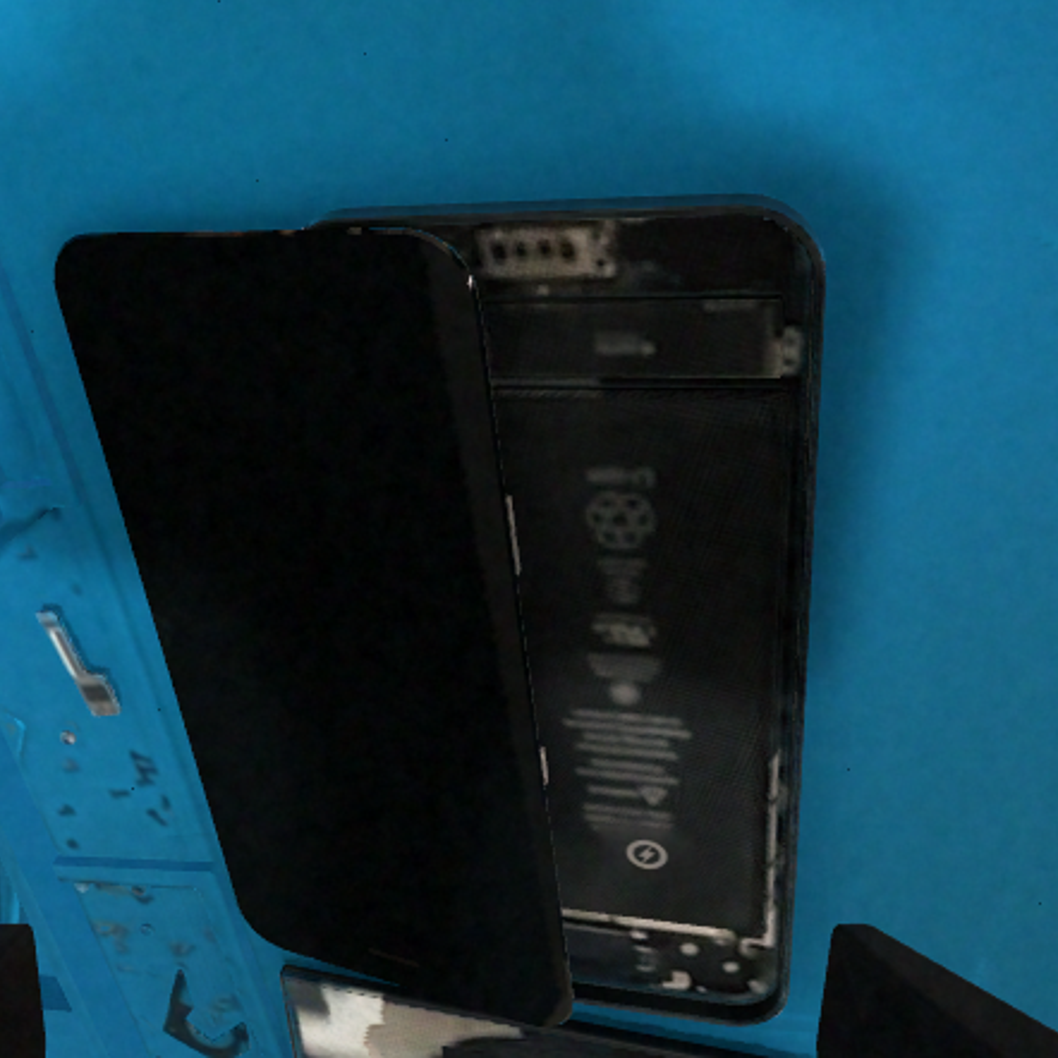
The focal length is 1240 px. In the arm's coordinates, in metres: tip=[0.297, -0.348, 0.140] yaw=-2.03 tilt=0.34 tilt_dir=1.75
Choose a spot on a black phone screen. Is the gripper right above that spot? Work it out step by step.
Black phone screen: pixel (384, 484)
Spot straight below the gripper: (568, 522)
Offset right in the image ≈ -0.023 m
Offset up in the image ≈ 0.006 m
Image right, in the arm's axes = (cos(yaw), sin(yaw)) = (cos(-2.03), sin(-2.03)) = (-0.443, -0.896)
Image up, in the arm's axes = (-sin(yaw), cos(yaw)) = (0.896, -0.443)
Move = offset right * image right + offset up * image up = -0.023 * (-0.443, -0.896) + 0.006 * (0.896, -0.443) = (0.016, 0.018) m
Goal = tip + move = (0.297, -0.348) + (0.016, 0.018) = (0.313, -0.330) m
Distance to move = sqrt(0.016^2 + 0.018^2) = 0.024 m
Lined up (within 0.02 m)? 0.024 >= 0.02, so no
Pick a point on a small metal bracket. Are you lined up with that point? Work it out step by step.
Small metal bracket: pixel (94, 700)
Spot straight below the gripper: (568, 522)
Offset right in the image ≈ -0.078 m
Offset up in the image ≈ -0.051 m
Image right, in the arm's axes = (cos(yaw), sin(yaw)) = (cos(-2.03), sin(-2.03)) = (-0.443, -0.896)
Image up, in the arm's axes = (-sin(yaw), cos(yaw)) = (0.896, -0.443)
Move = offset right * image right + offset up * image up = -0.078 * (-0.443, -0.896) + (-0.051) * (0.896, -0.443) = (-0.011, 0.092) m
Goal = tip + move = (0.297, -0.348) + (-0.011, 0.092) = (0.286, -0.256) m
Distance to move = sqrt((-0.011)^2 + 0.092^2) = 0.093 m
Lined up (within 0.02 m)? 0.093 >= 0.02, so no
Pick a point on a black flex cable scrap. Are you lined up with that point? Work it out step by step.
Black flex cable scrap: pixel (219, 1049)
Spot straight below the gripper: (568, 522)
Offset right in the image ≈ -0.063 m
Offset up in the image ≈ -0.143 m
Image right, in the arm's axes = (cos(yaw), sin(yaw)) = (cos(-2.03), sin(-2.03)) = (-0.443, -0.896)
Image up, in the arm's axes = (-sin(yaw), cos(yaw)) = (0.896, -0.443)
Move = offset right * image right + offset up * image up = -0.063 * (-0.443, -0.896) + (-0.143) * (0.896, -0.443) = (-0.100, 0.120) m
Goal = tip + move = (0.297, -0.348) + (-0.100, 0.120) = (0.197, -0.228) m
Distance to move = sqrt((-0.100)^2 + 0.120^2) = 0.156 m
Lined up (within 0.02 m)? 0.156 >= 0.02, so no
